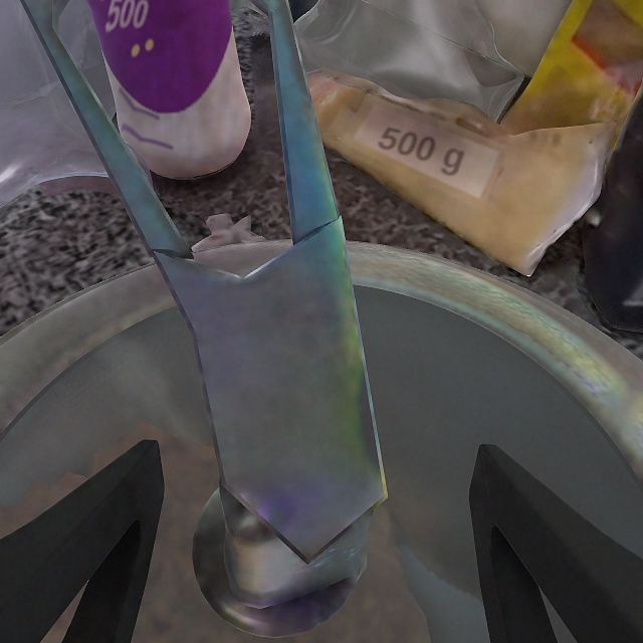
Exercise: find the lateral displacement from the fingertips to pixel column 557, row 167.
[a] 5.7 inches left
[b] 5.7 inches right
[b]
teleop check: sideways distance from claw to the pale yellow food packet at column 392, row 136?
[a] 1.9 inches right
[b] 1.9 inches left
[a]
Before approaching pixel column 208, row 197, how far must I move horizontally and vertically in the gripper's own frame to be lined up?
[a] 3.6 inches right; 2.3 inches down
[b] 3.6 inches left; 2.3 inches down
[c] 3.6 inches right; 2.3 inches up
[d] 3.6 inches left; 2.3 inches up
[b]
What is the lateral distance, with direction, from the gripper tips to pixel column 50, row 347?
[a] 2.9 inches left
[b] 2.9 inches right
[a]
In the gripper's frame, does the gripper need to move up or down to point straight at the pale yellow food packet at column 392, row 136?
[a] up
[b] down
[b]
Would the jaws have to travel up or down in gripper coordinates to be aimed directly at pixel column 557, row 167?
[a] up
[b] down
[b]
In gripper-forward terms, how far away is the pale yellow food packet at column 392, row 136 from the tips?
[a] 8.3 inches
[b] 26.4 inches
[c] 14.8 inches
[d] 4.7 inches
[c]
